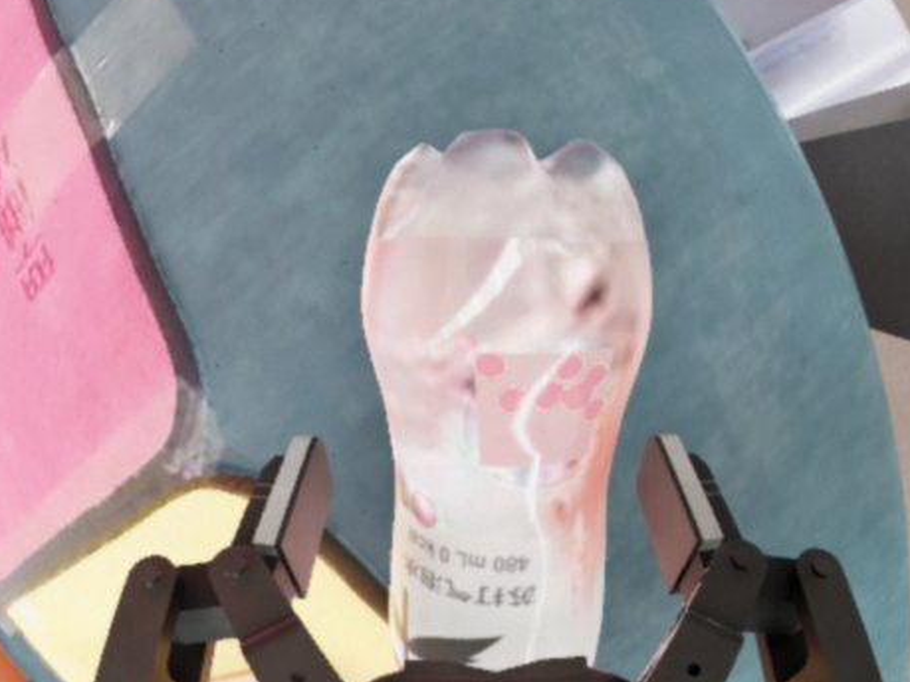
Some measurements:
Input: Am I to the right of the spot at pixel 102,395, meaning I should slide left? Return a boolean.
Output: true
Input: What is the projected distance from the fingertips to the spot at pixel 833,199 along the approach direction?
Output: 16.4 centimetres
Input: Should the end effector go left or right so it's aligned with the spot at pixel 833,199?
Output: right
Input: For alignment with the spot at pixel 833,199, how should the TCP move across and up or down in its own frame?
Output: right: 23.1 centimetres / up: 4.0 centimetres
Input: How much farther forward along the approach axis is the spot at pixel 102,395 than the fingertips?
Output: 2.4 centimetres
